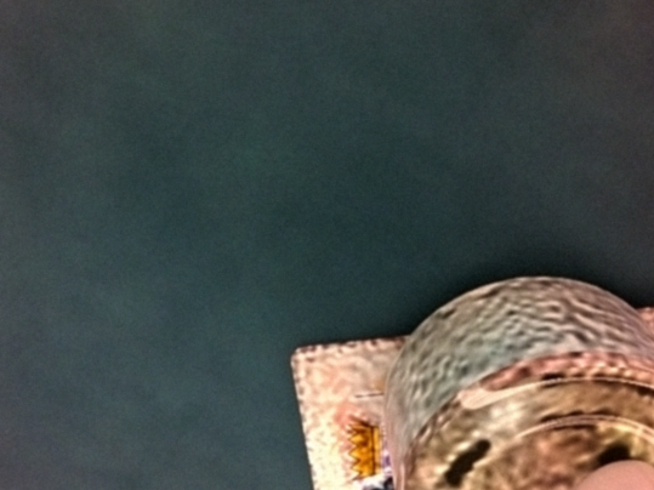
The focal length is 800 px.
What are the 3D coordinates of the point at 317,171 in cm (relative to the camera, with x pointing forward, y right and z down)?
(15.1, -0.2, -1.4)

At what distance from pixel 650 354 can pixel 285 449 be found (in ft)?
0.262

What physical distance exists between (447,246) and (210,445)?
2.70 inches

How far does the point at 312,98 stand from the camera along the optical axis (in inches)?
5.71

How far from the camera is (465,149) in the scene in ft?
0.493

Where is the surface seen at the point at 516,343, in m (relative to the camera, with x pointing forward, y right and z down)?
(0.137, 0.032, 0.017)

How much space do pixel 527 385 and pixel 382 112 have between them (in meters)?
0.054

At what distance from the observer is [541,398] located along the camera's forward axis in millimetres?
129

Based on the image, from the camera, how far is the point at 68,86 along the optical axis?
5.60 inches

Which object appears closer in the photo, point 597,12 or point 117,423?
point 597,12

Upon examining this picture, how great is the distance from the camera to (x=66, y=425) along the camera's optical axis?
17.3 centimetres

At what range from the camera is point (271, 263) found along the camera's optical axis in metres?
0.159

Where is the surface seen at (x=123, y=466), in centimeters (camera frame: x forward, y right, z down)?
(17.8, -4.6, 5.0)

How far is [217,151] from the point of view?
5.84 inches

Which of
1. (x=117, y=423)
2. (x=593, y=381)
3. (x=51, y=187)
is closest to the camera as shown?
(x=593, y=381)

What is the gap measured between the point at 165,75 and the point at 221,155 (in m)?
0.018

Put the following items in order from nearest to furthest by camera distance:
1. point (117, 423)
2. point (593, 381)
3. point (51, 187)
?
point (593, 381) < point (51, 187) < point (117, 423)

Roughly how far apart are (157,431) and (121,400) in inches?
0.42

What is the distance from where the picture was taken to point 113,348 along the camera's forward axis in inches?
6.51

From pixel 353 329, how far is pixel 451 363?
0.029 metres

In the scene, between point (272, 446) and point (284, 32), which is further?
point (272, 446)

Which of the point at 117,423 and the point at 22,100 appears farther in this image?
the point at 117,423

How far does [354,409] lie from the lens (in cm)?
17.0
